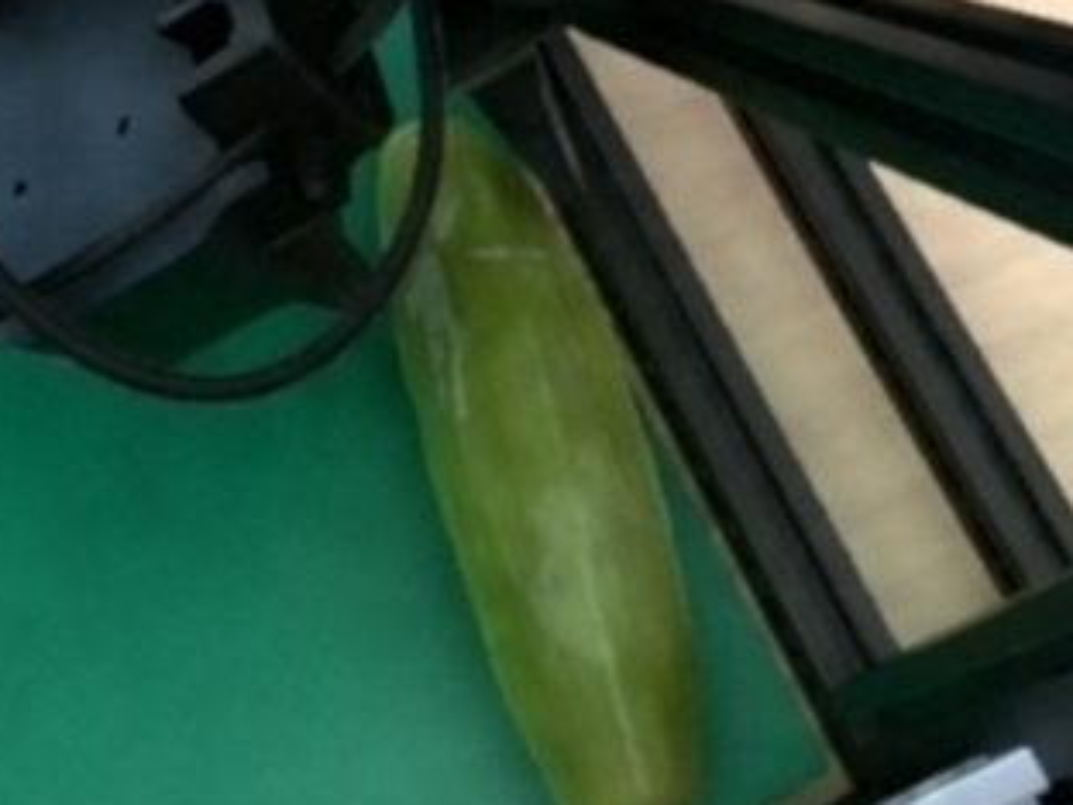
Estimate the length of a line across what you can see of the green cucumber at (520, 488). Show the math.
Actual size ≈ 4.5 cm
Opposite edges: (443, 513), (649, 449)
Size in the image = √((649 - 443)² + (513 - 449)²) = 216 px
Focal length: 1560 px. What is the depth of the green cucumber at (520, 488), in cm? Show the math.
Distance from the camera = focal length · actual size / size in the image = 1560 · 4.5 / 216 = 32.5 cm
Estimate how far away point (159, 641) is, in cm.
33.4
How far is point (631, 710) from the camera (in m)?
0.306
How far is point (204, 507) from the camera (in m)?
0.347
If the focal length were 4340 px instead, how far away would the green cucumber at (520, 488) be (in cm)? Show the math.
Distance from the camera = focal length · actual size / size in the image = 4340 · 4.5 / 216 = 90.4 cm
